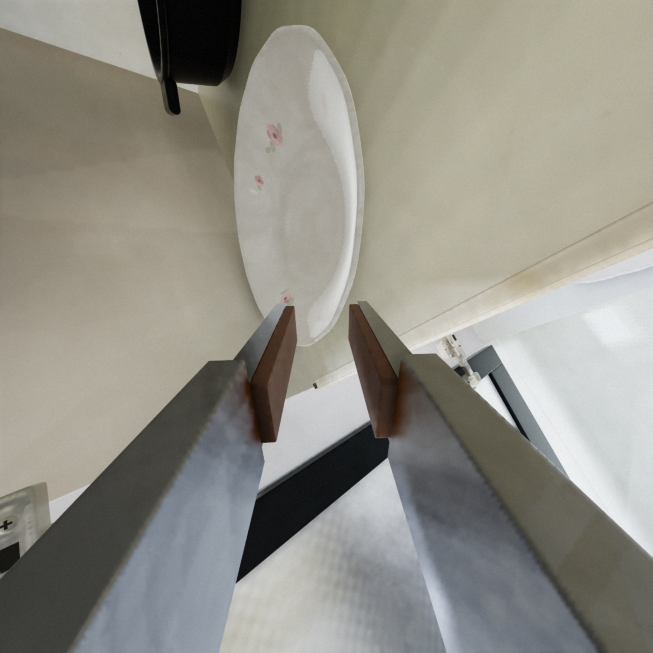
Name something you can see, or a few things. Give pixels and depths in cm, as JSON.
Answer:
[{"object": "white plate", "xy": [279, 177], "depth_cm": 19.0}]

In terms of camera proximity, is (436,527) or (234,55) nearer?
(436,527)

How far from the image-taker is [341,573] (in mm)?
181

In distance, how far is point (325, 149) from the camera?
138 millimetres

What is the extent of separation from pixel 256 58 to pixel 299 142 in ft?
0.146

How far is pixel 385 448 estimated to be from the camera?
23.7 cm

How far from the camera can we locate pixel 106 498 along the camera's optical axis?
1.7 cm

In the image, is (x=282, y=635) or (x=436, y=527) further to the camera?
(x=282, y=635)

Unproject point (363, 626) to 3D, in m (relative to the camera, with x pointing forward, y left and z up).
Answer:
(0.175, -0.030, -0.242)

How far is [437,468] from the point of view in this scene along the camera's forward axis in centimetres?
2.6

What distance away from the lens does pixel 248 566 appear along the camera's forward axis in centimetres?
15.3

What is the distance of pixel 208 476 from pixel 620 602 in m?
0.032

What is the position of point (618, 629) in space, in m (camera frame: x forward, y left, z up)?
(0.011, -0.015, -0.016)

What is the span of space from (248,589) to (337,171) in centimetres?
29.0

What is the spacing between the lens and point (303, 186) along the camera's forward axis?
0.555 ft

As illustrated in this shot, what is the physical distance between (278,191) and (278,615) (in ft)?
1.093

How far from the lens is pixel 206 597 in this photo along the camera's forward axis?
2.3cm

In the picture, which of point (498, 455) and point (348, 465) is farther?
point (348, 465)
